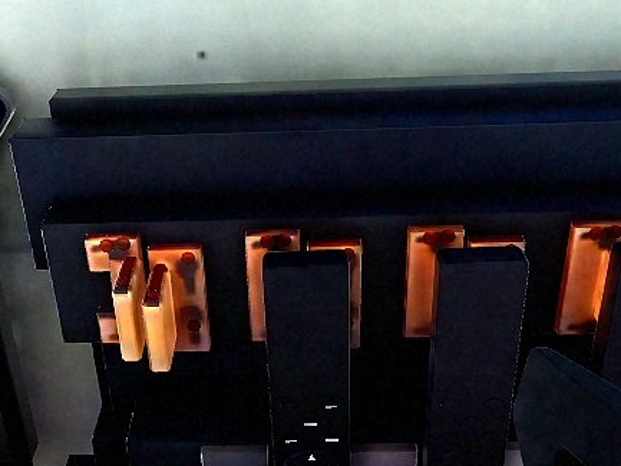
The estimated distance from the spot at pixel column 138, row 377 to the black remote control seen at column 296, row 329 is 11.7 centimeters.
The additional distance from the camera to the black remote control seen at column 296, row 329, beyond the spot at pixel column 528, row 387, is 19.0 centimeters.
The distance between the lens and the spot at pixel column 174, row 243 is 32.4 centimeters.
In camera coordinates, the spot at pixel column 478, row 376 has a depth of 32.4 centimeters.
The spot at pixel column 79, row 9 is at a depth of 36.3 centimeters.
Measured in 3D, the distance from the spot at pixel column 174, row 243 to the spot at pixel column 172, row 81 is 10.5 centimeters.
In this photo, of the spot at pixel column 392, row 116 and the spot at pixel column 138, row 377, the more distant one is the spot at pixel column 138, row 377.
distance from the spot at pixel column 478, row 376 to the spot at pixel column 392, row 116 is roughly 11.6 centimeters
